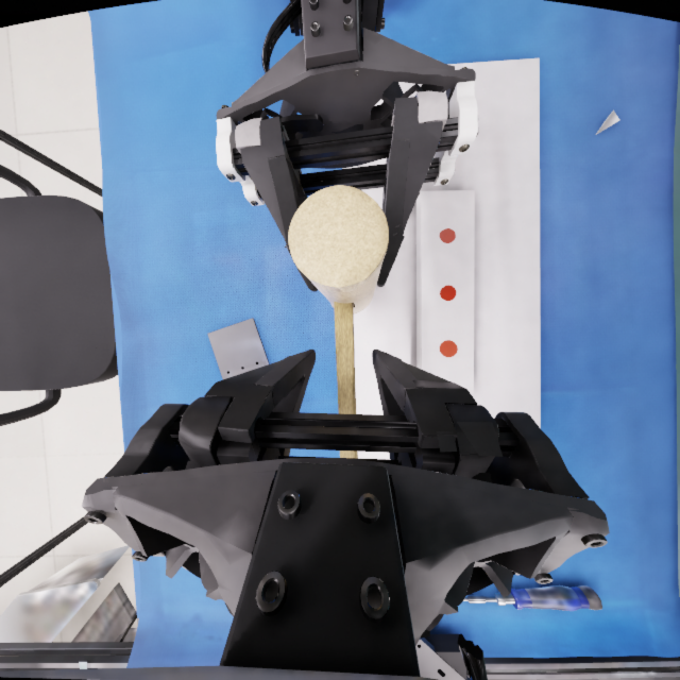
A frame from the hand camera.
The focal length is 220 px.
[request] What's the depth of the wooden hammer at (355, 238) in this frame? Don't use digits.
[reply] nine centimetres
[request] What's the depth of the screwdriver at (548, 598) in this frame? Don't use digits.
[reply] twenty-seven centimetres
[request] What's the depth of point (302, 289) in this frame? Don't use digits.
[reply] twenty-eight centimetres
